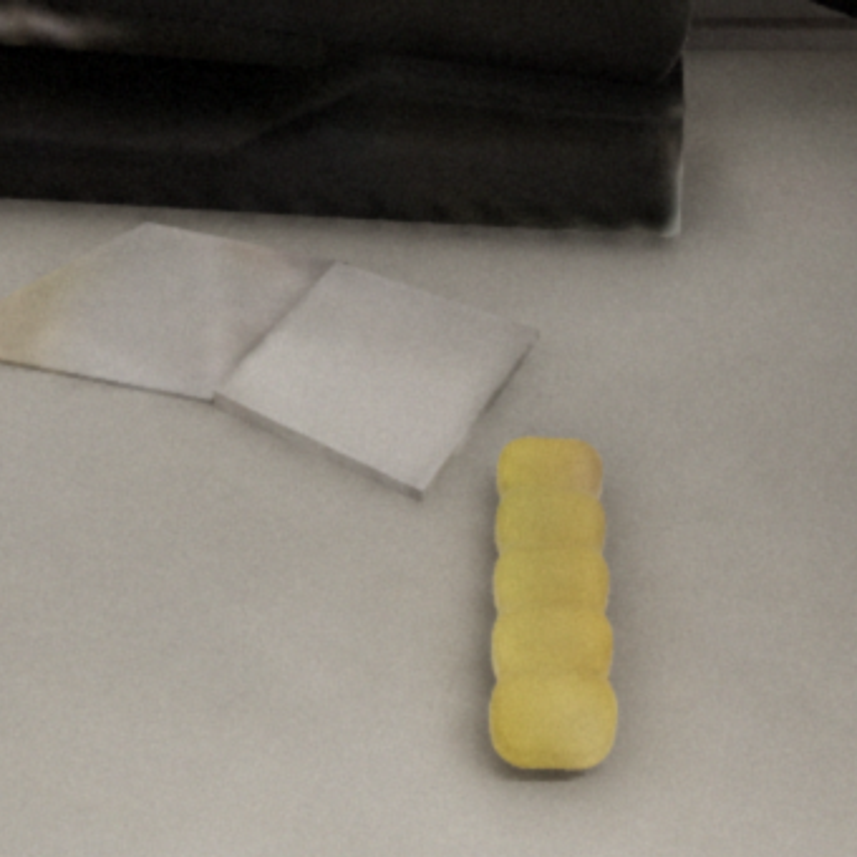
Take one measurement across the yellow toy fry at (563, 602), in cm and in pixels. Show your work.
Real span ≈ 1.2 cm
Opposite edges: (494, 602), (606, 602)
Span in pixels = 606 - 494 = 112 px
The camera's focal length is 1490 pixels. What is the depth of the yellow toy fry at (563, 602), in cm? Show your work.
Depth = focal length * real span / span in pixels = 1490 * 1.2 / 112 = 16.0 cm
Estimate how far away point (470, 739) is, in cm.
15.7
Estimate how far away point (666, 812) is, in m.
0.15
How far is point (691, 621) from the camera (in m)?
0.17
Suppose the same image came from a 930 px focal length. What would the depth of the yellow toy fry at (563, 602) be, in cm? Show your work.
Depth = focal length * real span / span in pixels = 930 * 1.2 / 112 = 10.0 cm
